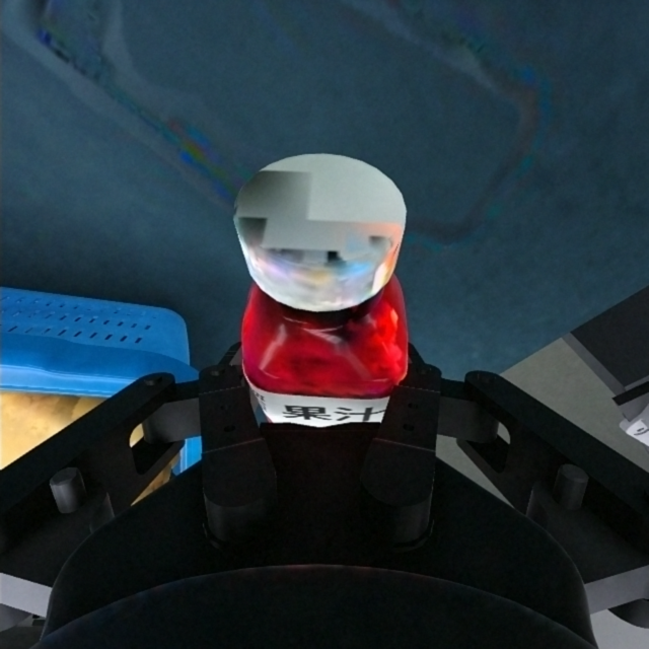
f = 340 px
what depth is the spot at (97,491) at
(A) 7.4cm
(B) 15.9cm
(A) 7.4cm
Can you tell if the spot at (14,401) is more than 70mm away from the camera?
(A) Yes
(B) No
(A) Yes
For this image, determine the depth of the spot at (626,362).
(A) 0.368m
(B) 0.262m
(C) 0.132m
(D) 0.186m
(A) 0.368m
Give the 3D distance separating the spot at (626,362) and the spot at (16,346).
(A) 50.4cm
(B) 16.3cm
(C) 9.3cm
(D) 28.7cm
(A) 50.4cm
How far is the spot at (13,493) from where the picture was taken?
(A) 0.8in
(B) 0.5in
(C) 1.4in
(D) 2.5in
(D) 2.5in
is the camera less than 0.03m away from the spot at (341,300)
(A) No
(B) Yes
(A) No
